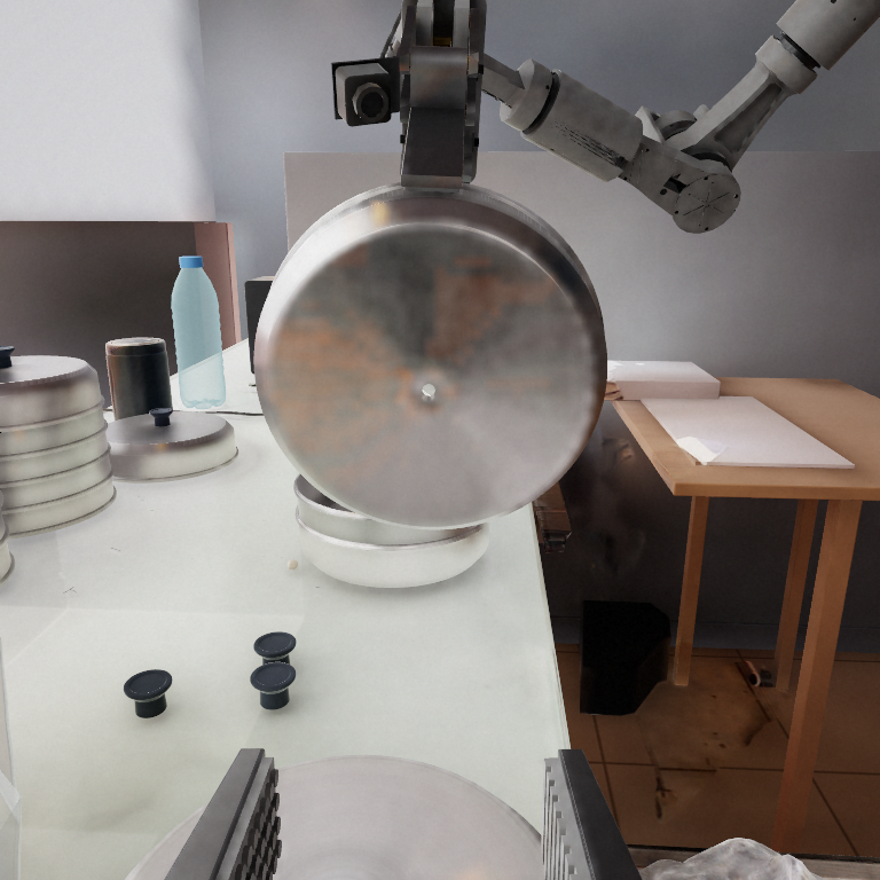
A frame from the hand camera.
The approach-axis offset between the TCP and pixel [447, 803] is 0.10m.
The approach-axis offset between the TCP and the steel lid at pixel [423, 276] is 0.16m.
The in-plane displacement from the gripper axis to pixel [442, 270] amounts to 0.01m right and 0.11m up.
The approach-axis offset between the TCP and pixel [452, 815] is 0.09m.
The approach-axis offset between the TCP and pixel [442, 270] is 0.16m.
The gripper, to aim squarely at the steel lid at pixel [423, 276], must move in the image up.
